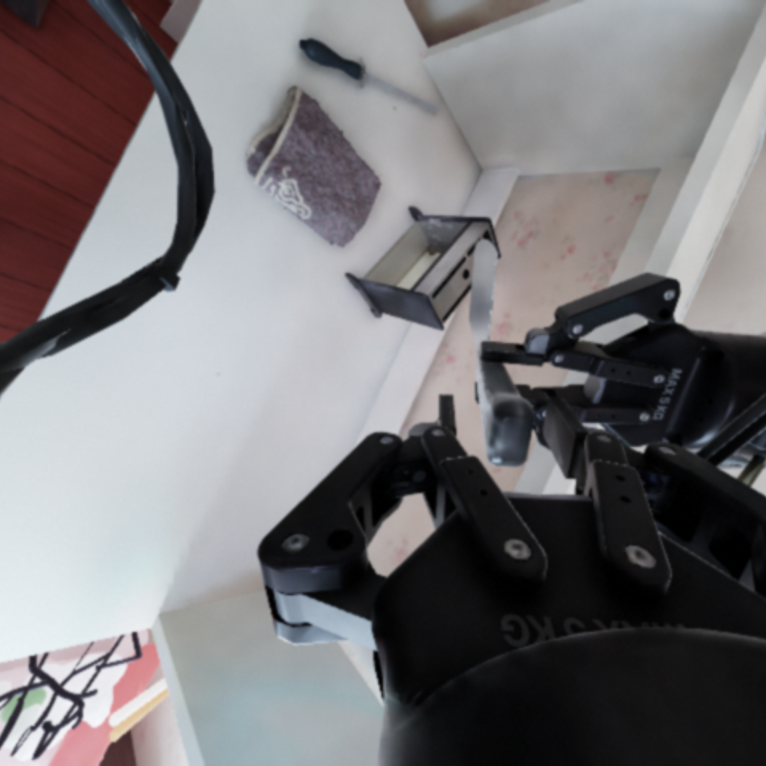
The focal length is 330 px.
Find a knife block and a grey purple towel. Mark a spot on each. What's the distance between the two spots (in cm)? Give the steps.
Knife block: at (426, 272), depth ~ 59.5 cm
Grey purple towel: at (311, 157), depth ~ 51.1 cm
Difference in the image plane ~ 22.9 cm
Depth difference = 59.5 - 51.1 = 8.4 cm
Total distance = sqrt(difference in the image plane**2 + depth difference**2) = sqrt(22.9**2 + 8.4**2) = 24.4 cm
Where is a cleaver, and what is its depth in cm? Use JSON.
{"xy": [508, 450], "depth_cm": 14.4}
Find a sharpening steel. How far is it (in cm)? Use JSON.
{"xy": [318, 48], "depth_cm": 48.6}
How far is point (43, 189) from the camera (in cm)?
82.9
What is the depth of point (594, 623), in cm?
6.3
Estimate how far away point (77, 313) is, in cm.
8.3
